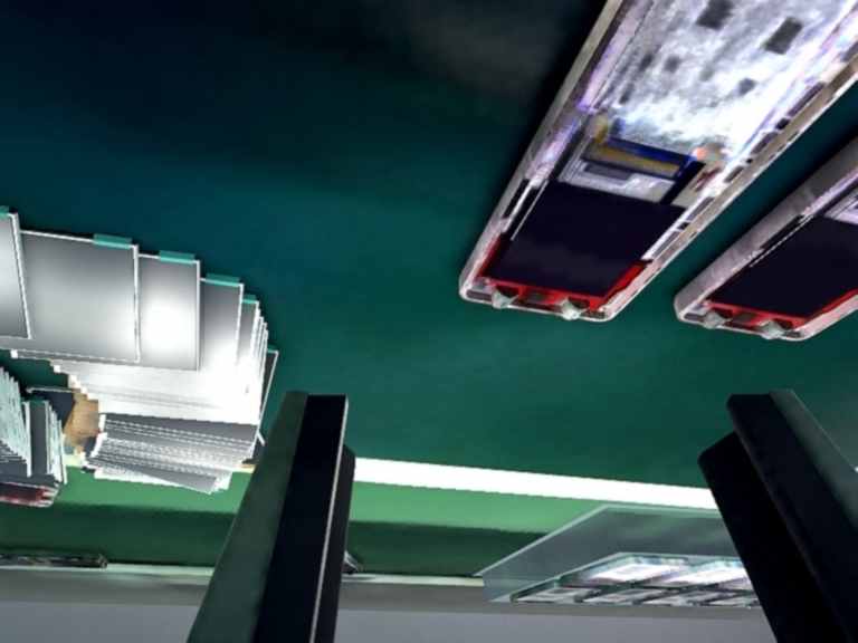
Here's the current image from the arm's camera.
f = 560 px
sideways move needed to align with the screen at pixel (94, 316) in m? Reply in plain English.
Centering the tool tip on the screen at pixel (94, 316) calls for a sideways translation of 0.131 m left.

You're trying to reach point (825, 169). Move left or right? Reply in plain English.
From the hand's current position, point (825, 169) is to the right.

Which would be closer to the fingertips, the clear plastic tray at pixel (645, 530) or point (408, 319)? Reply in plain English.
Of the two candidates, the clear plastic tray at pixel (645, 530) and point (408, 319), the one nearest the TCP is point (408, 319).

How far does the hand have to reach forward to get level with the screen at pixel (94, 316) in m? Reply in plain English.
Only counting the approach direction, the screen at pixel (94, 316) is forward of the fingertip plane by 0.056 m.

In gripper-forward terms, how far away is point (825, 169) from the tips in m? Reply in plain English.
Along where the gripper points, the separation between its tips and point (825, 169) is 0.054 m.

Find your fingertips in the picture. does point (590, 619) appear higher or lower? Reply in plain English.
In the picture, point (590, 619) appears lower than the fingertips.

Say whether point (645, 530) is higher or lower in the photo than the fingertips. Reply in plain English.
In the photo, point (645, 530) appears lower than the fingertips.

